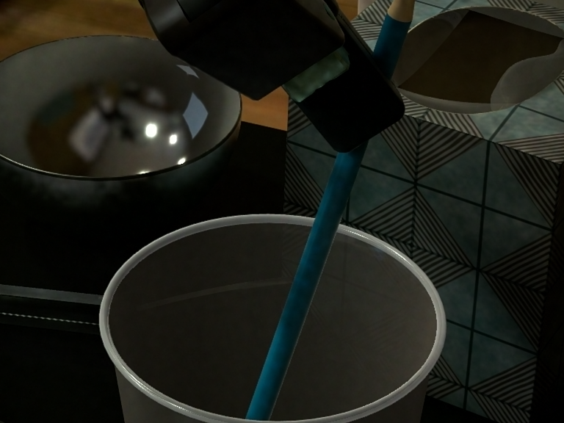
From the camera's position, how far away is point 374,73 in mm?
499

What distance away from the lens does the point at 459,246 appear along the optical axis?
2.431 feet

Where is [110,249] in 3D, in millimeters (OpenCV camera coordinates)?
(-77, 17, 870)

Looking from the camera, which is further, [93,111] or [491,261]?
[93,111]

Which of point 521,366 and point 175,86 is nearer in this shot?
point 521,366

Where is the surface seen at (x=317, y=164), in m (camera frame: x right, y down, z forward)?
(0.014, -0.018, 0.756)

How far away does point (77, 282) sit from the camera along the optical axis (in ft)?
2.787

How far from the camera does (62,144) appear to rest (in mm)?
911

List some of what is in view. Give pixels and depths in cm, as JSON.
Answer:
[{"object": "blue stick", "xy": [346, 175], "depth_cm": 52.2}]

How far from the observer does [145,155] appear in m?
0.913

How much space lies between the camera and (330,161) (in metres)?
0.752

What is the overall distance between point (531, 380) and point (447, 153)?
101mm

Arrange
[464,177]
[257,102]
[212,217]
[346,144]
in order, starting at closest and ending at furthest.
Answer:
[346,144] → [464,177] → [212,217] → [257,102]

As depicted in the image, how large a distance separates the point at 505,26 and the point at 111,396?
0.734 feet

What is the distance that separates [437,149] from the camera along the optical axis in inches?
28.41

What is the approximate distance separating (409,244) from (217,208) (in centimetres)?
16.6

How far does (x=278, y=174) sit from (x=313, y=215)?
154mm

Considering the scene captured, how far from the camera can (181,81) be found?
0.908m
